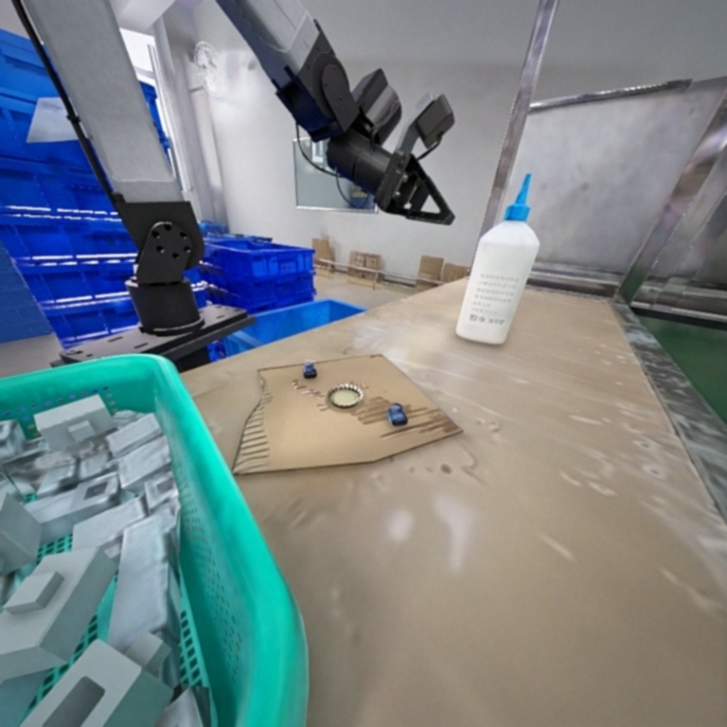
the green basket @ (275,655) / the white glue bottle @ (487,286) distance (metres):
0.38
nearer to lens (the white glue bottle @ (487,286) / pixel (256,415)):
pixel (256,415)
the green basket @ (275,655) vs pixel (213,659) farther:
pixel (213,659)
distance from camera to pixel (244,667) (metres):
0.06
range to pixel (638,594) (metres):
0.12
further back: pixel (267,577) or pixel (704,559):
pixel (704,559)
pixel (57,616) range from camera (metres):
0.07
